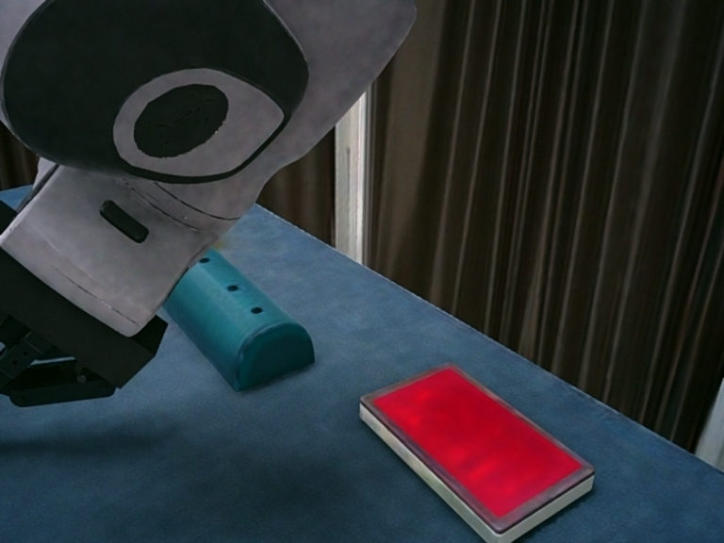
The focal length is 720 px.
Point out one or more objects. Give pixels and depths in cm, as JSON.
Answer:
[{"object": "teal half-cylinder", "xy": [226, 305], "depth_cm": 49.5}, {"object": "red flat box", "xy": [505, 462], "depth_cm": 39.9}]

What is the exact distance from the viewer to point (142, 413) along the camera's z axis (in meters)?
0.45

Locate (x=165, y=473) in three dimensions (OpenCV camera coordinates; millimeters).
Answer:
(-112, 115, 409)

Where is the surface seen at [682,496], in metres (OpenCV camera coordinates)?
(0.177, 0.124, 0.398)

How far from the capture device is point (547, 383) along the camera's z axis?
19.15 inches

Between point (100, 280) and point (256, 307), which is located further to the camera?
point (256, 307)

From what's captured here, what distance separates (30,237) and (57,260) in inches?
0.50

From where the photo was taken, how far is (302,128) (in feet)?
1.00

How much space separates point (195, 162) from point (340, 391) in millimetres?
256

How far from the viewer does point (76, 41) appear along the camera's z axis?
0.645ft

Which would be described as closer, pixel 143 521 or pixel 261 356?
pixel 143 521

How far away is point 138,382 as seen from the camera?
0.48 metres

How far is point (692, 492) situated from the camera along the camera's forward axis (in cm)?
40.1

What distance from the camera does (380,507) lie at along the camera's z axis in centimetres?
38.9

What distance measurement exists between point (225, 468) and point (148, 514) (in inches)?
1.93

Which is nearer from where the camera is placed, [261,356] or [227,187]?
[227,187]

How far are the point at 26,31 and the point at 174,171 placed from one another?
0.07 meters

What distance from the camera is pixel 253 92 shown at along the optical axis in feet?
0.78
